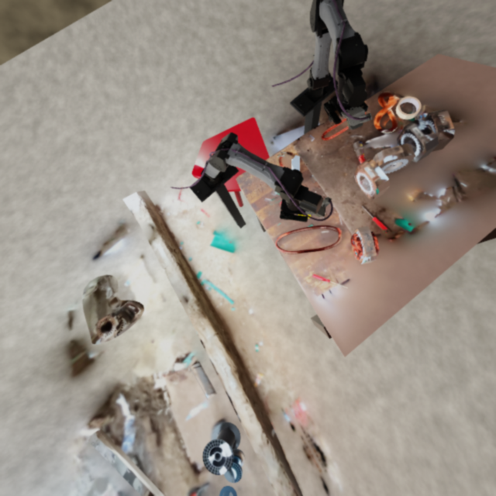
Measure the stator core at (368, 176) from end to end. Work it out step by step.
True size ≈ 15.6 cm
Edges: (359, 164), (382, 194)
Apparent size = √((382 − 359)² + (194 − 164)²) = 38 px
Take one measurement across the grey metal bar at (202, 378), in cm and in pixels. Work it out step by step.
True size ≈ 23.1 cm
Edges: (194, 364), (212, 396)
Apparent size = √((212 − 194)² + (396 − 364)²) = 37 px
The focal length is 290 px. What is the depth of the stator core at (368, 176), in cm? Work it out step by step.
Distance from the camera = focal length × true size ÷ apparent size = 290 × 15.6 ÷ 38 = 119.1 cm
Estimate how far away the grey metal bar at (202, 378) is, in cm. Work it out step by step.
Distance from the camera = focal length × true size ÷ apparent size = 290 × 23.1 ÷ 37 = 181.1 cm
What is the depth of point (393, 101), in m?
1.259
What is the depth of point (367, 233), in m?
1.078
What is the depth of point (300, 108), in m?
1.323
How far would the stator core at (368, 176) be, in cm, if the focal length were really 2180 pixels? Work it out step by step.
Distance from the camera = focal length × true size ÷ apparent size = 2180 × 15.6 ÷ 38 = 894.9 cm
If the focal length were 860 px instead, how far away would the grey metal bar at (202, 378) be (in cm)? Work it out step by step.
Distance from the camera = focal length × true size ÷ apparent size = 860 × 23.1 ÷ 37 = 536.9 cm
